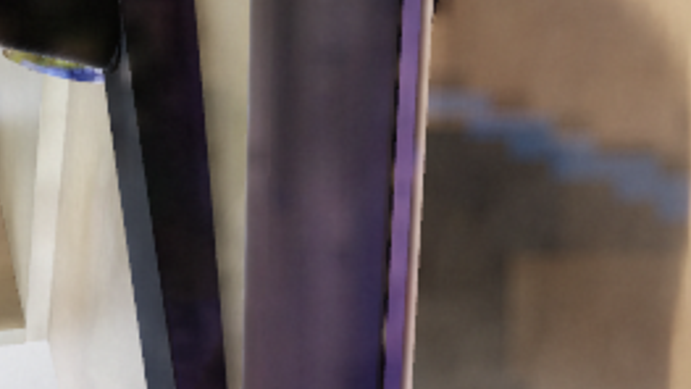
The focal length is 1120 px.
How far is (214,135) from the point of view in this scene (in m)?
0.41

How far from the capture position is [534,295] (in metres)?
0.23

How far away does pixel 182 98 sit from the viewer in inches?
16.13

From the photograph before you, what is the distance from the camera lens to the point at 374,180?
83 millimetres

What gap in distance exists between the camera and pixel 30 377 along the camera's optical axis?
48.32 inches

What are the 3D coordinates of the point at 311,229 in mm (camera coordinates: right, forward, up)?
(-3, 83, -3)

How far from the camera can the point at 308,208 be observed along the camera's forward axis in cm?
8.3

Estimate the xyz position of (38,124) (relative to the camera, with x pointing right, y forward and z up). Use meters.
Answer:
(-0.187, 0.666, 0.043)

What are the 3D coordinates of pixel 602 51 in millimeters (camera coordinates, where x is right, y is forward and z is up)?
(45, 208, 25)

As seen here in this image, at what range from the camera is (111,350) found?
0.59m

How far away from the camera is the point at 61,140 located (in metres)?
0.67

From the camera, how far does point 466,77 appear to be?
249 millimetres
